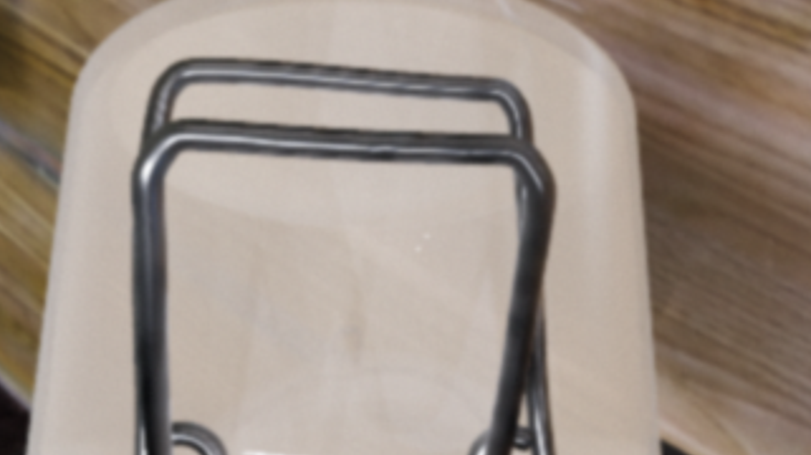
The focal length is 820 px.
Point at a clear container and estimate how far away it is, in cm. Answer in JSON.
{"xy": [425, 168], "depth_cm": 7.9}
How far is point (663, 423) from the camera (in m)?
0.338
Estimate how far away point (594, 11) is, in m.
0.292
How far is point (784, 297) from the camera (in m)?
0.290
